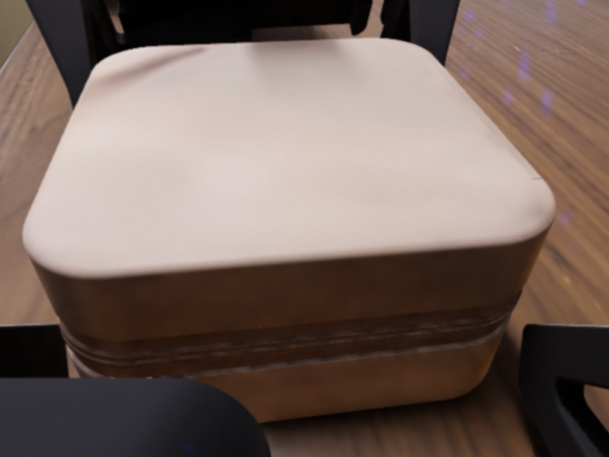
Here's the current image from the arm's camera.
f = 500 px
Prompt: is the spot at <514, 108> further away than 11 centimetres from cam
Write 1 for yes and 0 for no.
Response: 1

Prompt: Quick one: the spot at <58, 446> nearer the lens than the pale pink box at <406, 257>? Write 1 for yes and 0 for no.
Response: 1

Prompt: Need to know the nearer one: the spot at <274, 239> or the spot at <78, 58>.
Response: the spot at <274, 239>

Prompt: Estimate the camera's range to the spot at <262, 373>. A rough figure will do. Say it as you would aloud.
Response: ten centimetres

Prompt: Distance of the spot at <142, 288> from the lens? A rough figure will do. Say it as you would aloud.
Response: eight centimetres

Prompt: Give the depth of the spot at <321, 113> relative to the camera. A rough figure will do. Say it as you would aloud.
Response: twelve centimetres

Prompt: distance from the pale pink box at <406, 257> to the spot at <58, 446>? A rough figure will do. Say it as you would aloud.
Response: seven centimetres

